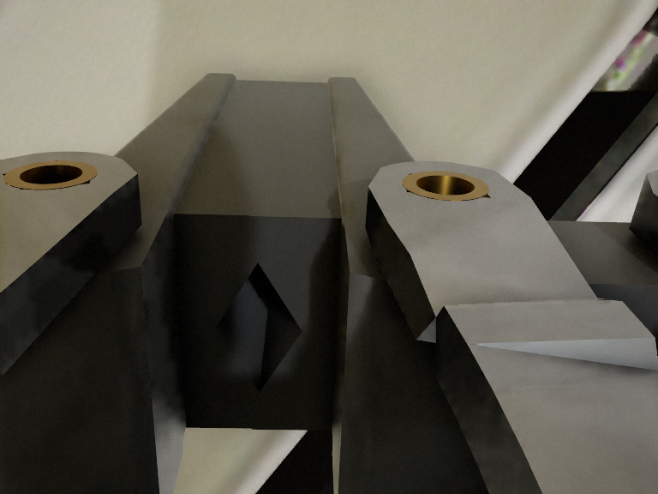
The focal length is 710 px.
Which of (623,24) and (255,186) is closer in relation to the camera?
(255,186)

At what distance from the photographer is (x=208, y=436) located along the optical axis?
0.120 meters

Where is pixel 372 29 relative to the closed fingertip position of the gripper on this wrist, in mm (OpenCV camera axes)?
(15, -22, 10)

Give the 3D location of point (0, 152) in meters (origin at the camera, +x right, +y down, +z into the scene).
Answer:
(-0.063, -0.018, 0.136)

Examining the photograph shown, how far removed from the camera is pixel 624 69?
0.145m

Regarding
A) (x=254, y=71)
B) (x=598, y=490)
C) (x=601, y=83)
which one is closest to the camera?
(x=598, y=490)

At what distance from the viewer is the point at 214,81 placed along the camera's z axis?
3.93 inches

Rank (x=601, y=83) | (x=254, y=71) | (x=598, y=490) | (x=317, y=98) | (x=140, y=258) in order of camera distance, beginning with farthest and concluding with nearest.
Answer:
(x=601, y=83)
(x=254, y=71)
(x=317, y=98)
(x=140, y=258)
(x=598, y=490)

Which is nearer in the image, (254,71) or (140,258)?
(140,258)

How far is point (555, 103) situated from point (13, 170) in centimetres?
8.5

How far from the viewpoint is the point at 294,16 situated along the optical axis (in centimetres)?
12.2

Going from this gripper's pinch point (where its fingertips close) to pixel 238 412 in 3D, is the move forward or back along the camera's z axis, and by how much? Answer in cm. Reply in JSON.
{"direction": "back", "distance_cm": 4.3}

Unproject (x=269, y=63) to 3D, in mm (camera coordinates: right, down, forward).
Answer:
(-10, -32, 123)

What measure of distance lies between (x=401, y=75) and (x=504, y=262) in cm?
8.3

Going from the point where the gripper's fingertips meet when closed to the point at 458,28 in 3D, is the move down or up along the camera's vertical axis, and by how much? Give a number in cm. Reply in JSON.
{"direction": "up", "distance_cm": 2.1}

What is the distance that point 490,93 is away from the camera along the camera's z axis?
11.3 centimetres

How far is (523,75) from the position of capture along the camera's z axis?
0.111 meters

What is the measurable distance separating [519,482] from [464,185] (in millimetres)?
29

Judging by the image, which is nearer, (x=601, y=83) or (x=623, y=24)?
(x=623, y=24)

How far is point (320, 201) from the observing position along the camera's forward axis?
0.201 ft

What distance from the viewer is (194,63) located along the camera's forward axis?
12.7 cm

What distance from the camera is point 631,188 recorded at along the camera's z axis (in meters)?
0.124

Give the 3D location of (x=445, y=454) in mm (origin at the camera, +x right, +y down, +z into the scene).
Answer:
(9, 15, 52)

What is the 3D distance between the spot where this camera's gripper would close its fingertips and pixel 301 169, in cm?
4.1

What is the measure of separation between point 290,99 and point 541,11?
1.77 inches
